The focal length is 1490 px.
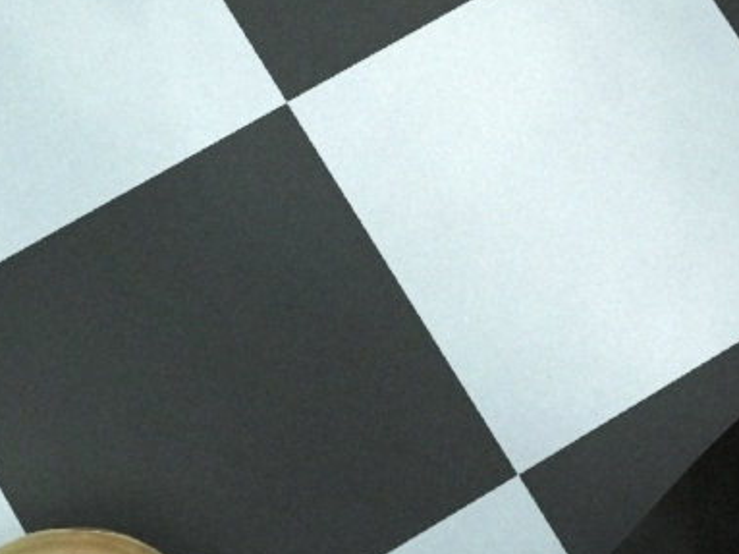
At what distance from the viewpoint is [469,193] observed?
0.14 m

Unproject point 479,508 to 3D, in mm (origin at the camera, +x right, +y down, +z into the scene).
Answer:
(10, 20, 131)

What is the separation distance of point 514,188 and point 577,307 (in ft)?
0.04

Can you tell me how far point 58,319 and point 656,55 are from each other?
0.197 ft

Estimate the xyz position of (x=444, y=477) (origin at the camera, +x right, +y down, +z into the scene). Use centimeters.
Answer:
(0.7, 1.8, 13.1)

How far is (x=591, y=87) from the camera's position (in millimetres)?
140

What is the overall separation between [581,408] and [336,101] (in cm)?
3.5

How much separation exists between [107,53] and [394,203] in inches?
1.16

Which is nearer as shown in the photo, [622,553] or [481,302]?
[622,553]

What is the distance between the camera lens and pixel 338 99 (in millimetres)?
137

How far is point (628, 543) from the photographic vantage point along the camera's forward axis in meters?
0.07

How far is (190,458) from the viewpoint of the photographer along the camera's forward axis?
12.9 cm

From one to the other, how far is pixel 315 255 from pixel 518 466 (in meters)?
0.03

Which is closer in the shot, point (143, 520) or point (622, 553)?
point (622, 553)

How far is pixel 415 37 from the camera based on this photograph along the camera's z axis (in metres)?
0.14

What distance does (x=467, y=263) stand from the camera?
135 mm

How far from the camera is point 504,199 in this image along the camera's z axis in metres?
0.14

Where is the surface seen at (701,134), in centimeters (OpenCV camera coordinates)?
(3.0, -1.3, 14.1)

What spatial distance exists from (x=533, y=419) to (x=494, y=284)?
1.3cm

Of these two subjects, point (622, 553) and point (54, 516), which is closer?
point (622, 553)

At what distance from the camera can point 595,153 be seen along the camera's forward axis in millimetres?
139
